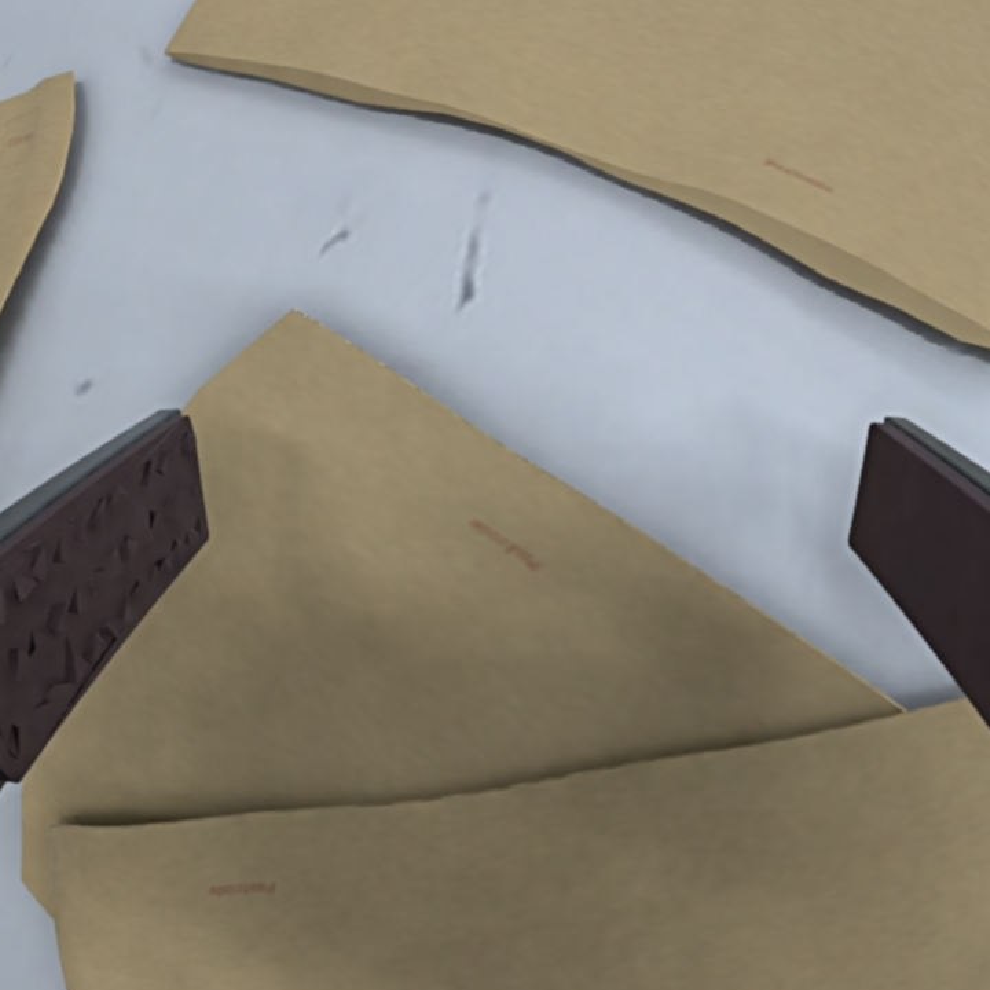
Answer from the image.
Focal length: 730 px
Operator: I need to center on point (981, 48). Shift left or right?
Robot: Right
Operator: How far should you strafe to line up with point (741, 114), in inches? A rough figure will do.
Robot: Right: 2 in
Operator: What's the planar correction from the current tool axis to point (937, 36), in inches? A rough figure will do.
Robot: Right: 4 in and up: 4 in
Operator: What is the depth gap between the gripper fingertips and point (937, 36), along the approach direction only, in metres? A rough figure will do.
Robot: 0.08 m
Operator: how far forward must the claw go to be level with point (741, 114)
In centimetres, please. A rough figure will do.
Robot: 7 cm
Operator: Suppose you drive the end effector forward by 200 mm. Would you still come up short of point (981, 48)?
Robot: No
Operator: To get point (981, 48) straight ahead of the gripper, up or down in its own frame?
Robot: Up
